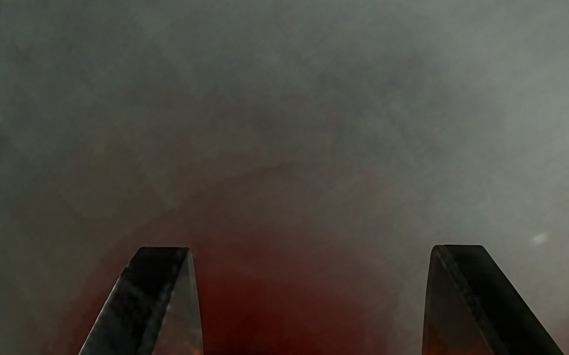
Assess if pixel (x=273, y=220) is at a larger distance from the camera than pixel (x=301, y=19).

yep

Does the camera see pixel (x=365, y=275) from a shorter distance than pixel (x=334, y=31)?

nope

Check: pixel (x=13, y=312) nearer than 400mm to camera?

yep

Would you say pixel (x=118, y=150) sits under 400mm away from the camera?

yep

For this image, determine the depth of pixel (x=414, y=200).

Around 175mm.

